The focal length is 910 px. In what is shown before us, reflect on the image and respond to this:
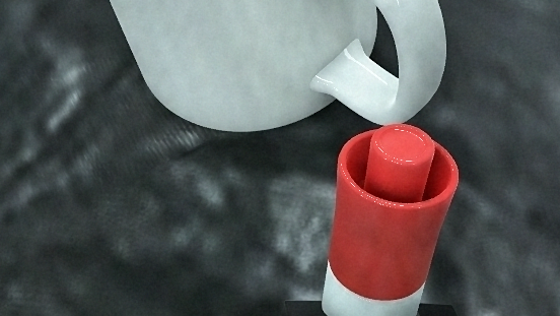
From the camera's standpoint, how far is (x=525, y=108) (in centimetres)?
29.9

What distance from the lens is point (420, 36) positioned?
24.3 centimetres

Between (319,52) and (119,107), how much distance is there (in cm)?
8.2

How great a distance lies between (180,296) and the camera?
28.3cm

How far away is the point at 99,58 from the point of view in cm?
34.1

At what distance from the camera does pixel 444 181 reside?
0.144 metres

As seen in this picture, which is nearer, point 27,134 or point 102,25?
point 27,134

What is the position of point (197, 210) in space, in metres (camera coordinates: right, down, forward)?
(-0.027, 0.017, 0.298)

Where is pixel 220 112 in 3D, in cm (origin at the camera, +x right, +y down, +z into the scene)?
(-2.0, -1.5, 30.2)

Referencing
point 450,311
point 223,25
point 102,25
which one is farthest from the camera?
point 102,25

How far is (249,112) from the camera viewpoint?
11.82 inches

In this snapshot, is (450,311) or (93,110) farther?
(93,110)

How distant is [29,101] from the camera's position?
33.6 centimetres

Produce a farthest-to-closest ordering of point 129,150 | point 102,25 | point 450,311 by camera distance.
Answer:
1. point 102,25
2. point 129,150
3. point 450,311

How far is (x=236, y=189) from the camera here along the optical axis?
0.300m

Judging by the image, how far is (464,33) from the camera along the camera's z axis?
0.320 meters

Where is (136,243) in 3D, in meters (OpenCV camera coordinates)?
(-0.047, 0.028, 0.296)

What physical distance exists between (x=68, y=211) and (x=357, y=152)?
181 millimetres

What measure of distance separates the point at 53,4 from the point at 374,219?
0.840 ft

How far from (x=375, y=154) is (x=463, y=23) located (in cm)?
19.7

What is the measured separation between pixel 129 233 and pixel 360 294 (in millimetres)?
161

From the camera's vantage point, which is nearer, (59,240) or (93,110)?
(59,240)

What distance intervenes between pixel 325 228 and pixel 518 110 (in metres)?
0.075
